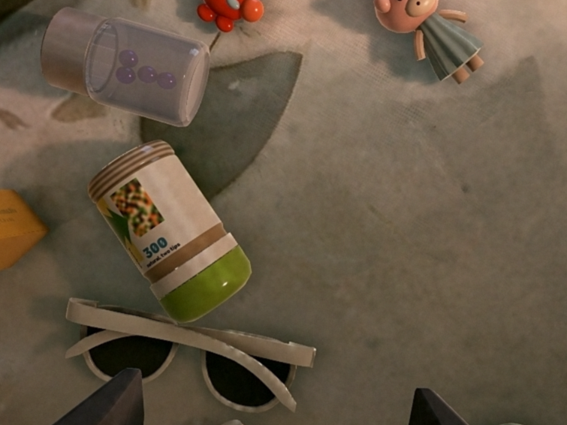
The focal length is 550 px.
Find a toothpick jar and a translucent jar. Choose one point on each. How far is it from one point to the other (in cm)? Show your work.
Toothpick jar: pixel (163, 192), depth ≈ 23.5 cm
Translucent jar: pixel (121, 67), depth ≈ 23.6 cm
Gap across the image ≈ 5.7 cm
Depth gap = 23.6 − 23.5 = 0.1 cm
Total distance = √(gap across the image² + depth gap²) = √(5.7² + 0.1²) = 5.7 cm
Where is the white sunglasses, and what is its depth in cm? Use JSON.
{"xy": [248, 365], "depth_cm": 24.9}
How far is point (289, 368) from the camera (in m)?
0.266
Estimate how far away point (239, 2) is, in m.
0.263
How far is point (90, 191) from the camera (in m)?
0.241
